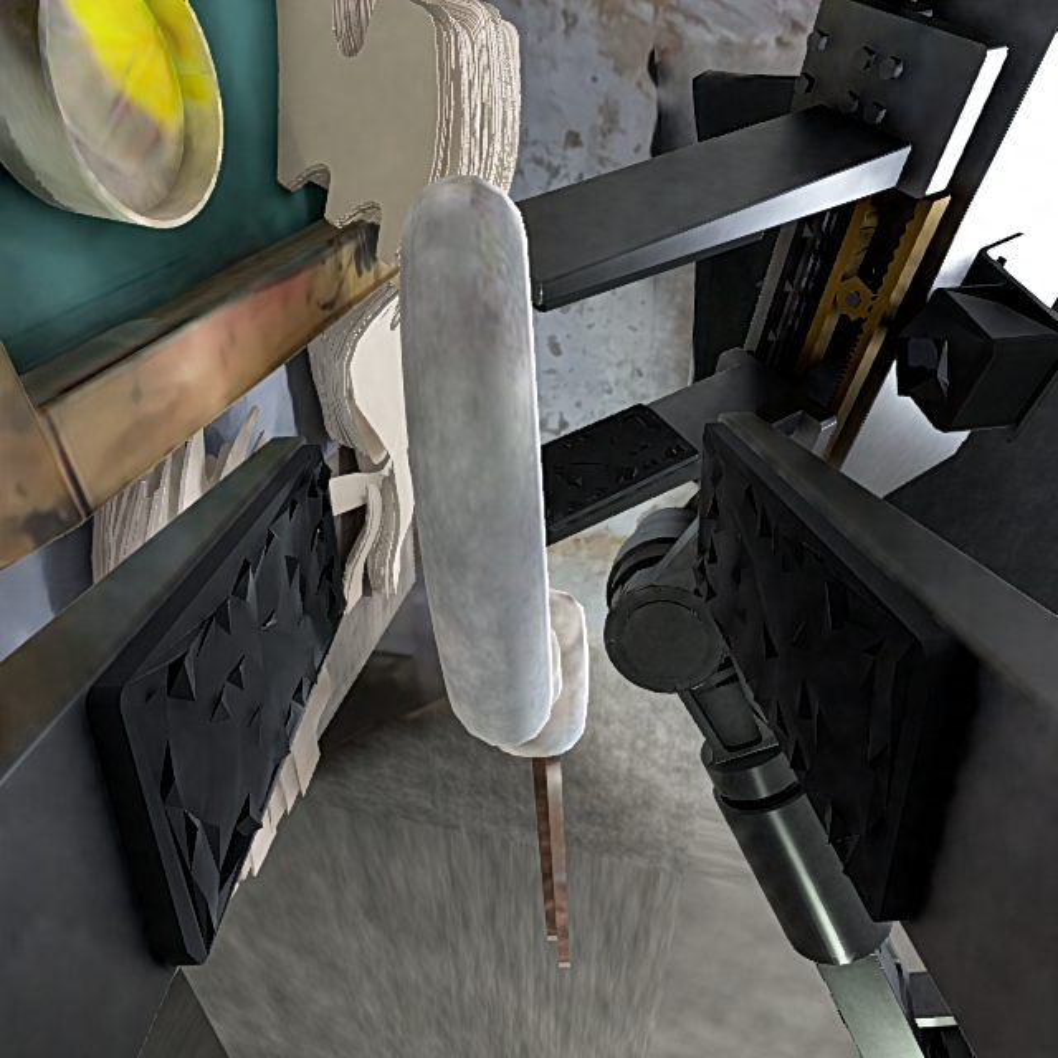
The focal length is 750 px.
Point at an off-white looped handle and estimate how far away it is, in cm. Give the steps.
Location: (496, 625)
Edges: (425, 583), (547, 565)
Span in pixels = sqrt((547 - 425)^2 + (583 - 565)^2) = 123 px
True span: about 1.5 cm
Depth = focal length * true span / span in pixels = 750 * 1.5 / 123 = 9.1 cm
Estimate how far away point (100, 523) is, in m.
0.285
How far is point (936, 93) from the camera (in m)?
0.141
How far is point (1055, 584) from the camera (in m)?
0.712
